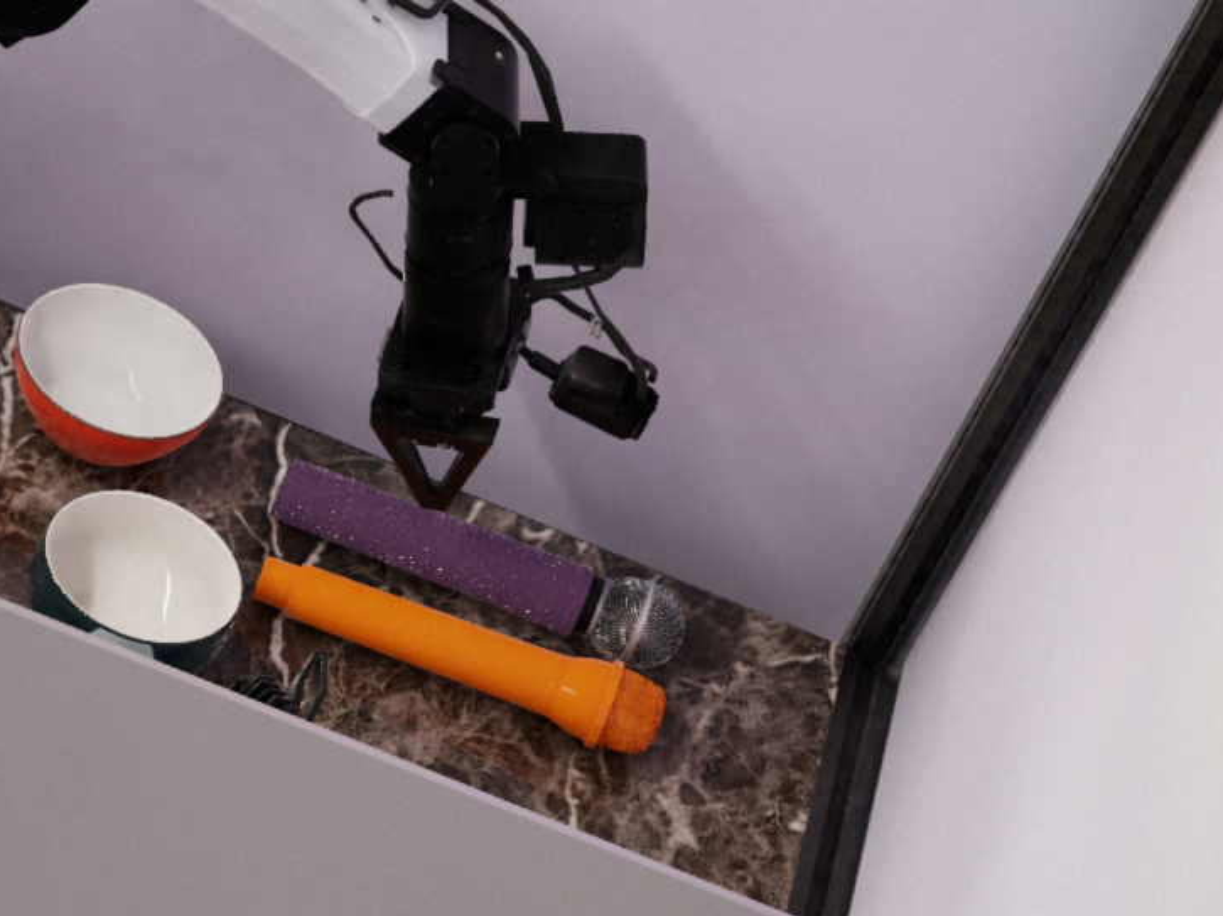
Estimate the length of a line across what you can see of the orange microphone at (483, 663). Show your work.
True size ≈ 23.6 cm
Endpoints: (254, 587), (661, 723)
Size in the image = √((661 − 254)² + (723 − 587)²) = 429 px
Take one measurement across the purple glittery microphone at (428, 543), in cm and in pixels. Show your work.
True size ≈ 24.0 cm
Endpoints: (280, 488), (682, 639)
Size in the image = √((682 − 280)² + (639 − 488)²) = 429 px
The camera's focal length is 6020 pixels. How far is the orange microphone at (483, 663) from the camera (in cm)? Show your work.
Distance = focal length × true size / size in the image = 6020 × 23.6 / 429 = 331.2 cm
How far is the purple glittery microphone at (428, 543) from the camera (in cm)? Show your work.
Distance = focal length × true size / size in the image = 6020 × 24.0 / 429 = 336.8 cm
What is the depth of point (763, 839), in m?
3.347
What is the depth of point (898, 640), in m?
3.503
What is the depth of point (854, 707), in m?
3.500
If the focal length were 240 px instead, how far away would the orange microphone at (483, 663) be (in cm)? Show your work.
Distance = focal length × true size / size in the image = 240 × 23.6 / 429 = 13.2 cm
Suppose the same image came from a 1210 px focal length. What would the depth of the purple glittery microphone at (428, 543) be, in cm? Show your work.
Distance = focal length × true size / size in the image = 1210 × 24.0 / 429 = 67.7 cm
